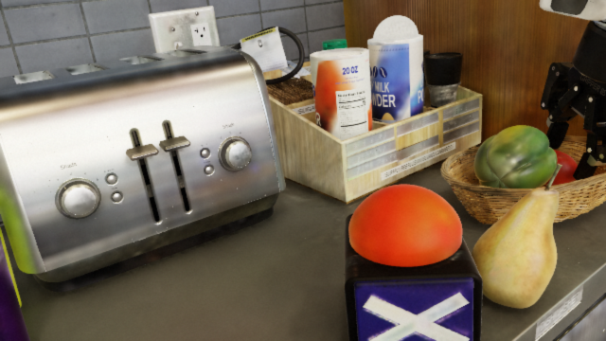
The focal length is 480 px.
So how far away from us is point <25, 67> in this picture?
Around 25.8 inches.
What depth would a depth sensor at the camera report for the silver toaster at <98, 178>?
Depth: 18.7 inches.
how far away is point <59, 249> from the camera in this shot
The camera is 18.3 inches from point <59, 249>.
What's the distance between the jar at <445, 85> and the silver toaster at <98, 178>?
Roughly 20.0 inches.
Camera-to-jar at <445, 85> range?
Around 28.6 inches.
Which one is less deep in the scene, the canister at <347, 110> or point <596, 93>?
It's point <596, 93>.
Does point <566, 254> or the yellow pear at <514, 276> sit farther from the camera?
Farther: point <566, 254>
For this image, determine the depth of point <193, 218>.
The camera is 21.0 inches from point <193, 218>.
